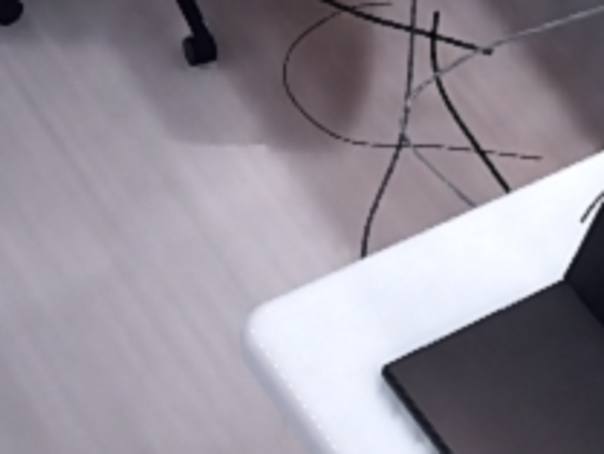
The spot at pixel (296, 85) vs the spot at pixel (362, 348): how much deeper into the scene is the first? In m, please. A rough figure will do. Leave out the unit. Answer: 1.3
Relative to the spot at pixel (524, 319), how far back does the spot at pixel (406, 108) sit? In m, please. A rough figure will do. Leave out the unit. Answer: 1.2
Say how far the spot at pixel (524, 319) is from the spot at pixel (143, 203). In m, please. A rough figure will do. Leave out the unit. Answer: 1.2
